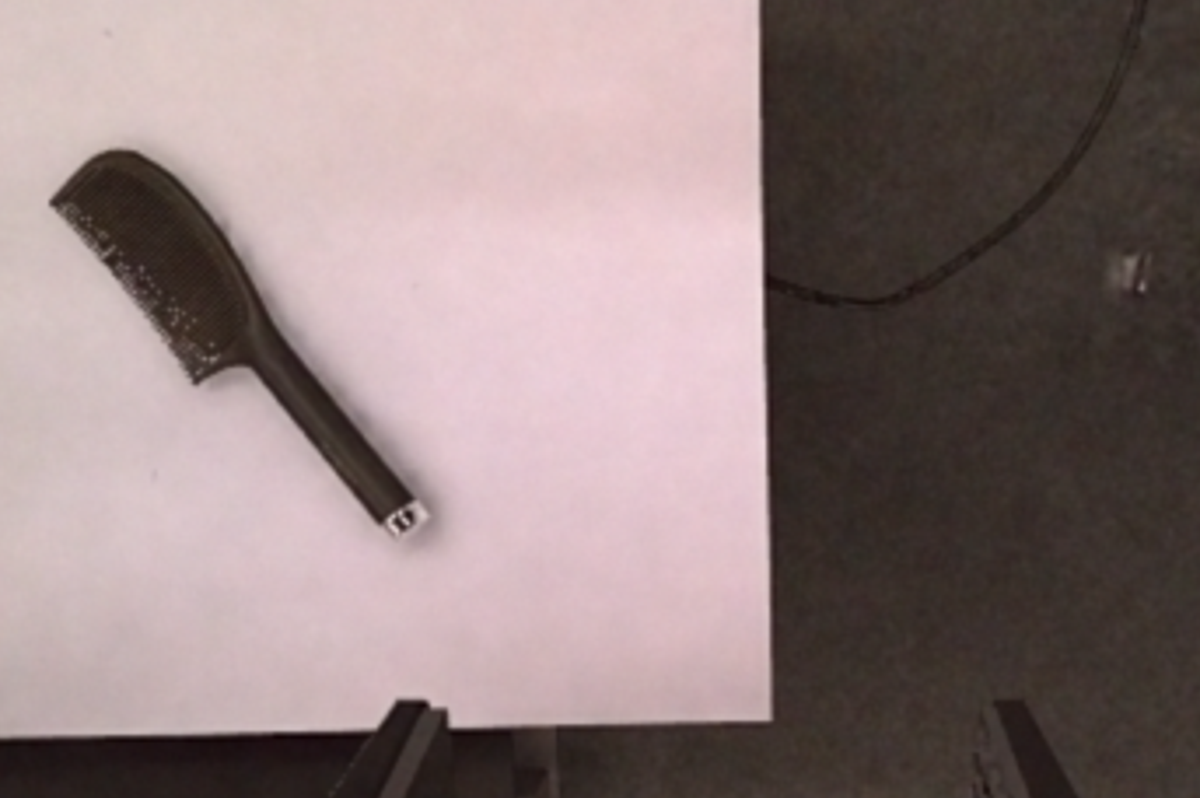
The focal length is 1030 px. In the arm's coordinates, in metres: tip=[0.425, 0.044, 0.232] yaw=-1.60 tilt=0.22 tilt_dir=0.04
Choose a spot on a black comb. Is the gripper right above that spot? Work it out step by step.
Black comb: pixel (148, 208)
Spot straight below the gripper: (749, 447)
Offset right in the picture ~ -0.262 m
Offset up in the picture ~ 0.103 m
Picture right, in the arm's axes = (cos(yaw), sin(yaw)) = (cos(-1.60), sin(-1.60)) = (-0.029, -1.000)
Picture up, in the arm's axes = (-sin(yaw), cos(yaw)) = (1.000, -0.029)
Move = offset right * picture right + offset up * picture up = -0.262 * (-0.029, -1.000) + 0.103 * (1.000, -0.029) = (0.111, 0.259) m
New position = tip + move = (0.425, 0.044) + (0.111, 0.259) = (0.536, 0.303) m
Length of the move = sqrt(0.111**2 + 0.259**2) = 0.282 m
Lined up (within 0.02 m)? 0.282 >= 0.02, so no
